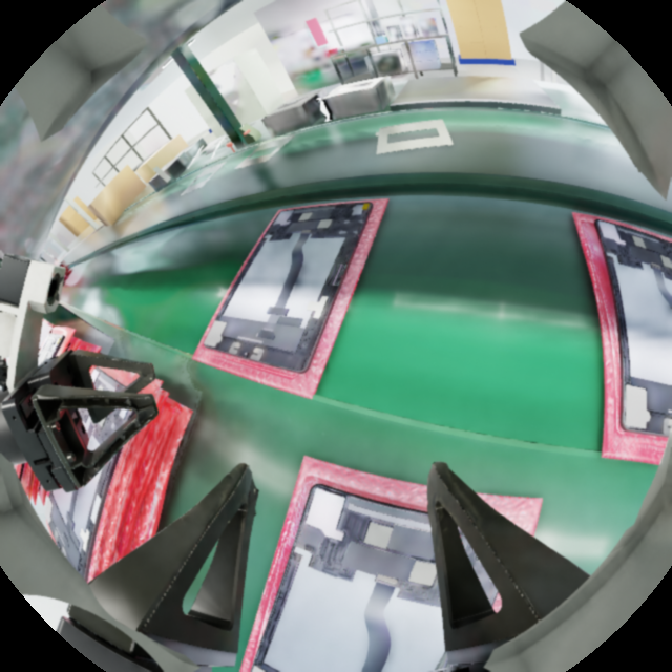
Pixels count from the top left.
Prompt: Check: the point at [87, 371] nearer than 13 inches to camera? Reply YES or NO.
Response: YES

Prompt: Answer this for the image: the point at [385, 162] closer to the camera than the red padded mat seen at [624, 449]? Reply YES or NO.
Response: NO

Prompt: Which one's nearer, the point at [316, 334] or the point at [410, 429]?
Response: the point at [410, 429]

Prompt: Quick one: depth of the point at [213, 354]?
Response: 12.9 inches

